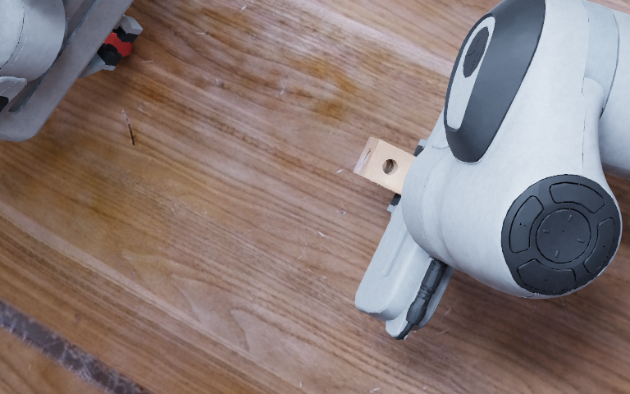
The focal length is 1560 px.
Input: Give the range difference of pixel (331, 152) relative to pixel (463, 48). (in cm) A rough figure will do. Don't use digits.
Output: Thirty-three centimetres.
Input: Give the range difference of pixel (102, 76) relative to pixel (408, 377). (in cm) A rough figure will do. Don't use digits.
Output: Twenty-three centimetres.
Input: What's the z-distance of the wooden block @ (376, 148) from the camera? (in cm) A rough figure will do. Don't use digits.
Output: One hundred eleven centimetres.
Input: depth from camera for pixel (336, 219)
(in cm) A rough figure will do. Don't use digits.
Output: One hundred twenty-five centimetres.
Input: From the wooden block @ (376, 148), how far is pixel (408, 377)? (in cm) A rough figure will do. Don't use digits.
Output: Nineteen centimetres.
